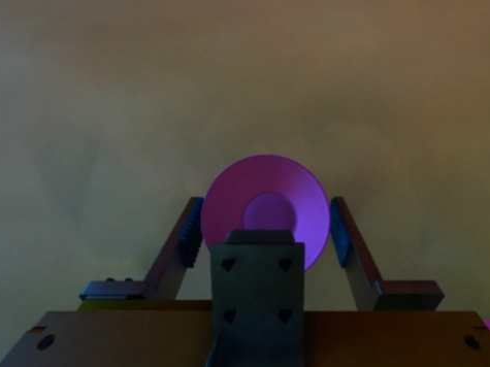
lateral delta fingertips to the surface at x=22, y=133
It comes to 25.0 centimetres left.

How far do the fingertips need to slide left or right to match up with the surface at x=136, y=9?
From here, 14.8 centimetres left.

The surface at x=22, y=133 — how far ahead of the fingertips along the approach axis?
Around 9.5 centimetres to go.

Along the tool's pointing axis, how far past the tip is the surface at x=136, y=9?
Roughly 19.1 centimetres ahead of the tips.

